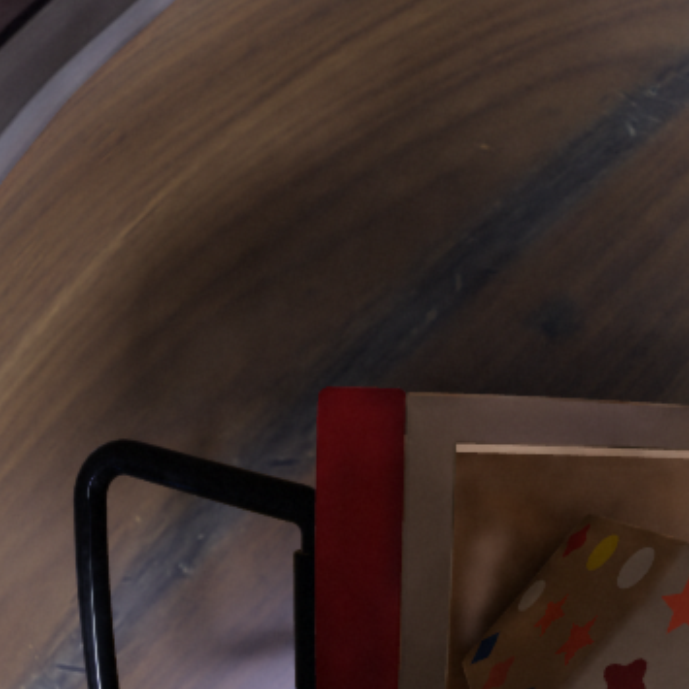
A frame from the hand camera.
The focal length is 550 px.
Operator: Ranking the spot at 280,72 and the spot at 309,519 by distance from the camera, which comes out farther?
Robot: The spot at 280,72.
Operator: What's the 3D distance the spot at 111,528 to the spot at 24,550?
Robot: 4.1cm.
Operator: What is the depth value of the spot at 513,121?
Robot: 18.0cm.
